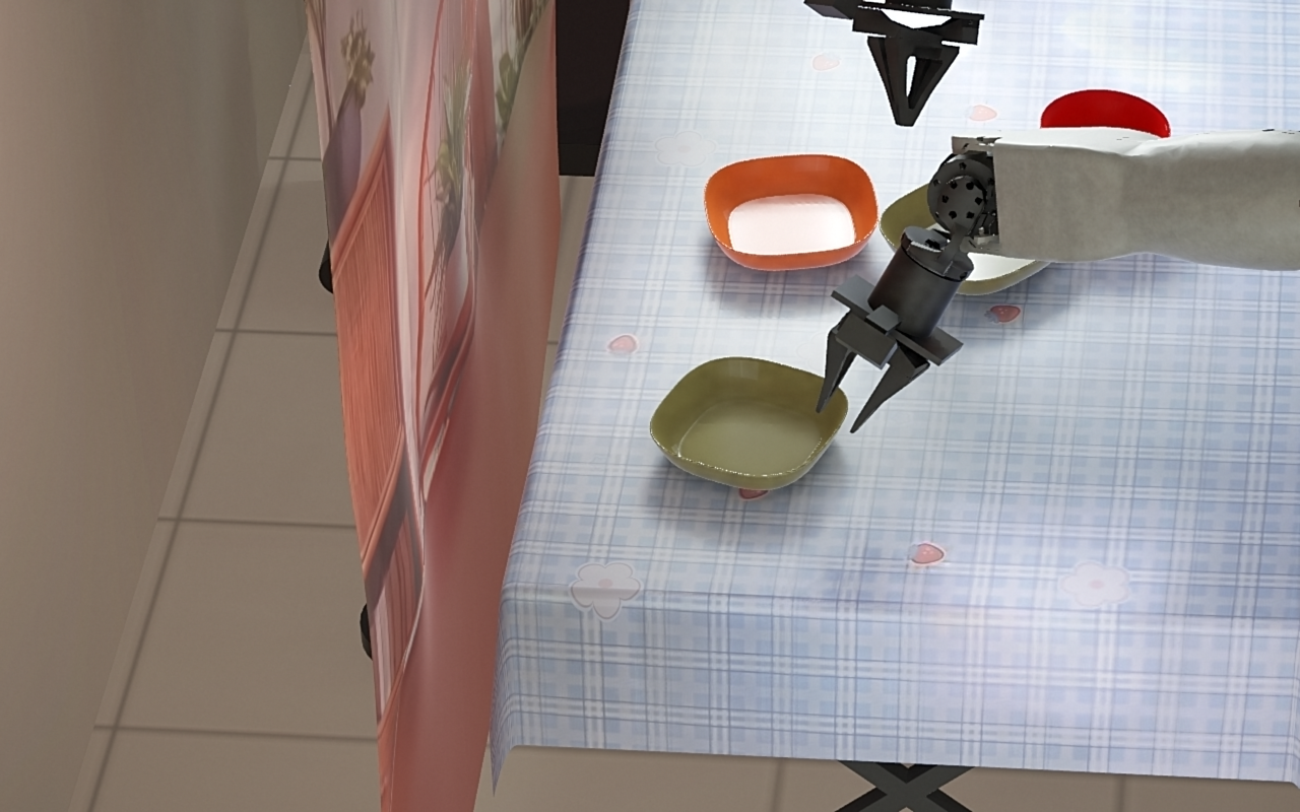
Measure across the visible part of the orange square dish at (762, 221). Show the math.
True span: about 14.6 cm
Edges: (706, 219), (878, 204)
Span in the image = sqrt((878 - 706)^2 + (219 - 204)^2) = 173 px
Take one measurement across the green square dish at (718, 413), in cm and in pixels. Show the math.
True span: about 13.8 cm
Edges: (665, 397), (828, 446)
Span in the image = sqrt((828 - 665)^2 + (446 - 397)^2) = 170 px
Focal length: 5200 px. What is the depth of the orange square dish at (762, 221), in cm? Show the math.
Depth = focal length * true span / span in the image = 5200 * 14.6 / 173 = 438.8 cm
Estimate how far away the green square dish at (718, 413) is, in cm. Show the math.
Depth = focal length * true span / span in the image = 5200 * 13.8 / 170 = 422.1 cm
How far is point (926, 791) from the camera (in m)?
4.21
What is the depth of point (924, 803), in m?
4.22
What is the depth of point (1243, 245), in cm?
385.9
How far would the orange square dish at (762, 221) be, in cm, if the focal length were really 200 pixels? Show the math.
Depth = focal length * true span / span in the image = 200 * 14.6 / 173 = 16.9 cm
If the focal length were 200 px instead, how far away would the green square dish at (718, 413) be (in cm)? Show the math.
Depth = focal length * true span / span in the image = 200 * 13.8 / 170 = 16.2 cm
